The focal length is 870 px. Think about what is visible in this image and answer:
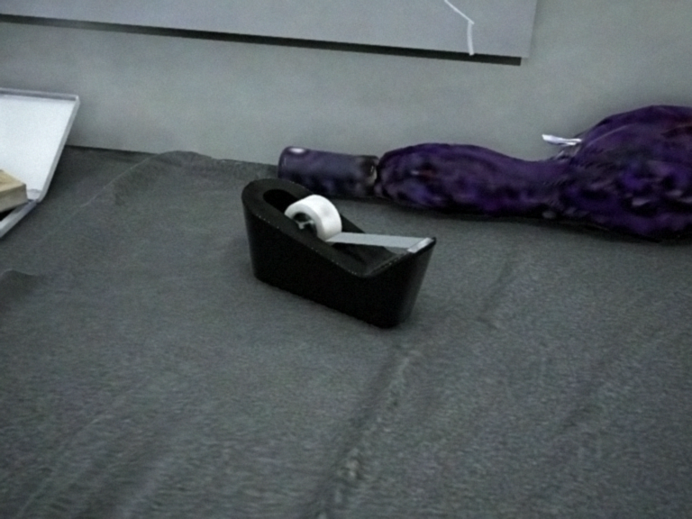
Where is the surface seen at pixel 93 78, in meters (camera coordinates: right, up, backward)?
(-0.250, 0.179, -0.863)

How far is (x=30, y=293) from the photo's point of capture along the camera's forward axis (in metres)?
0.64

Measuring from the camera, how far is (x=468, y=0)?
777 millimetres

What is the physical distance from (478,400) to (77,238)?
362 mm

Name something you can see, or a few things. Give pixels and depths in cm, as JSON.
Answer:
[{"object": "black tape dispenser", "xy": [330, 275], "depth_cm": 62.4}, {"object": "tape roll", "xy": [323, 212], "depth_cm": 63.5}, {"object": "purple umbrella", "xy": [593, 174], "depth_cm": 74.1}]

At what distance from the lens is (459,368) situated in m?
0.58

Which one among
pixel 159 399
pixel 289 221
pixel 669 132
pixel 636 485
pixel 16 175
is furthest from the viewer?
pixel 16 175

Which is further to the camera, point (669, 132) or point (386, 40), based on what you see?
point (386, 40)

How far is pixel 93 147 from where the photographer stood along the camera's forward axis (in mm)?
899

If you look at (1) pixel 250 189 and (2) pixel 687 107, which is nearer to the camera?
(1) pixel 250 189

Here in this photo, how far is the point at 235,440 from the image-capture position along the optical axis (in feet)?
1.68

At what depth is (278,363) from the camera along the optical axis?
1.910 feet

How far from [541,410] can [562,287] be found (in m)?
0.16

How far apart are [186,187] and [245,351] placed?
10.94 inches

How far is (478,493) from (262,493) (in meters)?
0.12

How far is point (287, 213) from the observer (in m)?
0.65

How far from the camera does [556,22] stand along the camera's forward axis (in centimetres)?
78.0

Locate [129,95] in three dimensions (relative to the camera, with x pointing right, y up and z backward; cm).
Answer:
(-21.6, 16.3, -86.7)
